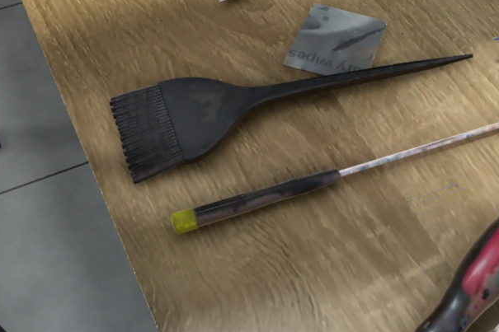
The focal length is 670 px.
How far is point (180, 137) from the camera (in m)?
0.345
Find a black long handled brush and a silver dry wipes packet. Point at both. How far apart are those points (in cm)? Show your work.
Black long handled brush: pixel (169, 119), depth ≈ 35.2 cm
Silver dry wipes packet: pixel (338, 42), depth ≈ 38.8 cm
Difference across the image ≈ 10.3 cm
Depth difference = 38.8 - 35.2 = 3.6 cm
Total distance = √(difference across the image² + depth difference²) = √(10.3² + 3.6²) = 10.9 cm
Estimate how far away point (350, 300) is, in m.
0.311
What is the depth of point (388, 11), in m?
0.407
